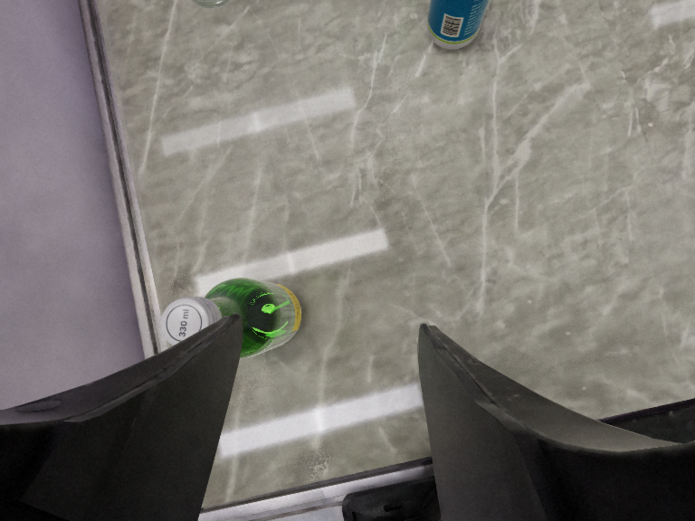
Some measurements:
| the surface at (596,405) observed depth | 386 millimeters |
| the surface at (607,131) observed depth | 411 millimeters |
| the surface at (381,250) observed depth | 417 millimeters |
| the surface at (690,244) observed depth | 394 millimeters |
| the surface at (322,488) observed depth | 398 millimeters |
| the surface at (63,311) observed depth | 360 millimeters |
| viewer distance to the surface at (537,29) | 428 millimeters |
| the surface at (690,244) → the surface at (63,311) length | 568 millimeters |
